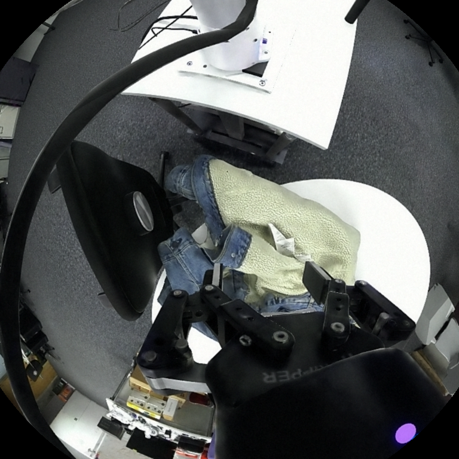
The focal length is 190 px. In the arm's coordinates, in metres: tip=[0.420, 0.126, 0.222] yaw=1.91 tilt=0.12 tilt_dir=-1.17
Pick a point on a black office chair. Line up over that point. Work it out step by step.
Black office chair: pixel (128, 219)
Going straight down, the gripper lands at: (254, 216)
Error right in the picture ≈ -0.287 m
Error up in the picture ≈ -0.005 m
Picture right, in the arm's axes = (cos(yaw), sin(yaw)) = (cos(1.91), sin(1.91)) = (-0.333, 0.943)
Picture up, in the arm's axes = (-sin(yaw), cos(yaw)) = (-0.943, -0.333)
Move = error right × picture right + error up × picture up = -0.287 × (-0.333, 0.943) + (-0.005) × (-0.943, -0.333) = (0.100, -0.269) m
New position = tip + move = (0.420, 0.126) + (0.100, -0.269) = (0.520, -0.143) m
Length of the move = √(0.100² + (-0.269)²) = 0.287 m
Lined up before moving (within 0.02 m)? 0.287 ≥ 0.02, so no
